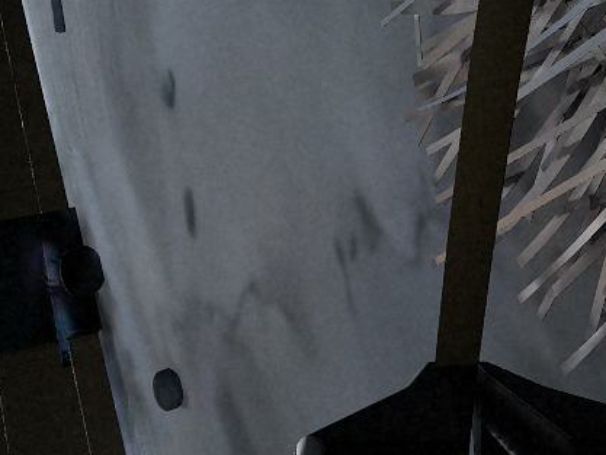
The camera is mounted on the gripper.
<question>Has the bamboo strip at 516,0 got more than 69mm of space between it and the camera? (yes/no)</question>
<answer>Yes.</answer>
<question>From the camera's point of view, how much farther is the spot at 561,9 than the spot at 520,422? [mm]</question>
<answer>575mm.</answer>
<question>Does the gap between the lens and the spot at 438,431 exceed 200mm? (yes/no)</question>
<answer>No.</answer>
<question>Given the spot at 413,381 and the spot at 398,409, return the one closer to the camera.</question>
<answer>The spot at 398,409.</answer>
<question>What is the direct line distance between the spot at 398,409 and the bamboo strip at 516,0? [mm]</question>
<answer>58mm.</answer>
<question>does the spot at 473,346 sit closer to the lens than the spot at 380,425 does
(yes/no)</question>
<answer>No.</answer>
